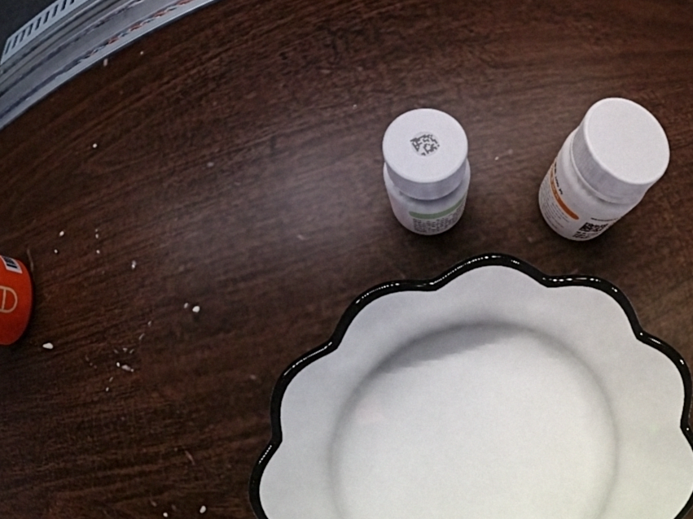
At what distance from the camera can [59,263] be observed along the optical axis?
0.204 metres

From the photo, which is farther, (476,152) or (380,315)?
(476,152)

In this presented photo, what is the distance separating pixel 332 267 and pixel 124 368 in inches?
4.44

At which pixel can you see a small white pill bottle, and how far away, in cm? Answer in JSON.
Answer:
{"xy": [583, 213], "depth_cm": 12.7}

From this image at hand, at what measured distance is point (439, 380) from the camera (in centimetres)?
14.6

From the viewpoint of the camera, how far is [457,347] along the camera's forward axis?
5.80 inches

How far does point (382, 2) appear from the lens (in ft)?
0.648

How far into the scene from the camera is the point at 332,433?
0.147 meters

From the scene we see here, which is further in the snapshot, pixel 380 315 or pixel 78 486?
pixel 78 486

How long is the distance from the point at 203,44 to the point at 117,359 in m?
0.178

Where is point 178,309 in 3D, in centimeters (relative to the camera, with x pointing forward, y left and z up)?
(18.1, 7.5, -2.2)

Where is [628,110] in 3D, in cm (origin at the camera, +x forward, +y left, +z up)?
(10.3, -8.4, 4.5)

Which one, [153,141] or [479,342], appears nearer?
[479,342]

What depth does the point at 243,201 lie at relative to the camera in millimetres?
186

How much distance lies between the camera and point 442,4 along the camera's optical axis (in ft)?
0.625

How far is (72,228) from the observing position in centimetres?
20.7

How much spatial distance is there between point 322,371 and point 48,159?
0.765 ft

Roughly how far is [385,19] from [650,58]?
14.0cm
